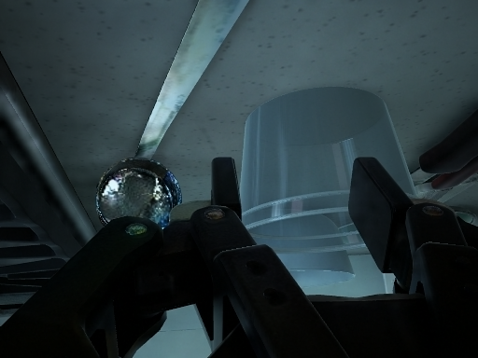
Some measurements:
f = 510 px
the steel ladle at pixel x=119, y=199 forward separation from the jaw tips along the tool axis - 0.166 metres
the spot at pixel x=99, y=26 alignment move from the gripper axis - 0.072 metres to the left; 0.043 metres up
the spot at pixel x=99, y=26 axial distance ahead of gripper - 0.068 metres
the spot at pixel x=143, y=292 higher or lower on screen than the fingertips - lower
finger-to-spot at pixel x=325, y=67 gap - 0.104 metres
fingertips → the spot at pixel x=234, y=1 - 0.078 metres
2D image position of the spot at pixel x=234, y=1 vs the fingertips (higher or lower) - higher
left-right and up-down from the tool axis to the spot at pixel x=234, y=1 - 0.016 metres to the left; 0.054 metres up
